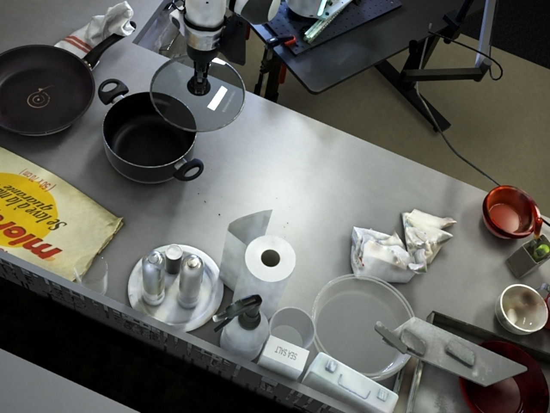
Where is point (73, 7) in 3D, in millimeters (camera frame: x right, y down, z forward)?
(-627, -617, 1975)

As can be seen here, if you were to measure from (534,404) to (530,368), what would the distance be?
0.083 meters

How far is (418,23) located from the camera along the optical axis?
2.093 metres

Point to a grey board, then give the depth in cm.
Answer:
(474,359), 148.5 cm

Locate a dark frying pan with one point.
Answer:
[54, 74]

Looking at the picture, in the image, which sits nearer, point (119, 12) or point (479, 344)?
point (479, 344)

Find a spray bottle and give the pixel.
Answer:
(236, 331)

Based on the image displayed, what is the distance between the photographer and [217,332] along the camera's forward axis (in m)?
1.537

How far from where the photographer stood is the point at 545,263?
178.2cm

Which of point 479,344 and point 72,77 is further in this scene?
point 72,77

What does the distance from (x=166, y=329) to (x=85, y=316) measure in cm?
82.7

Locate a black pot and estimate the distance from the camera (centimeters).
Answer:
(125, 123), 177.6 centimeters

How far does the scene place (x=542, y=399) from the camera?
1.478 metres

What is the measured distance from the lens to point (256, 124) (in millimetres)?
1864

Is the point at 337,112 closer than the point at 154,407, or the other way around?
the point at 154,407

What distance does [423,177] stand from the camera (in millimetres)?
1863

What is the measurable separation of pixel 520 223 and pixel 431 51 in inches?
54.31

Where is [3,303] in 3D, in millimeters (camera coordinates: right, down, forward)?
(-1034, 367, 2418)

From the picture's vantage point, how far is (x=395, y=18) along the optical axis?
6.850 ft

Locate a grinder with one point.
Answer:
[187, 290]

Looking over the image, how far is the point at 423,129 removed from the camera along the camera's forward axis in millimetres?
3165

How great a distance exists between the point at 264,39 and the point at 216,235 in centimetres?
66.6

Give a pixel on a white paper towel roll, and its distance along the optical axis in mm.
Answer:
(240,269), 1461 mm
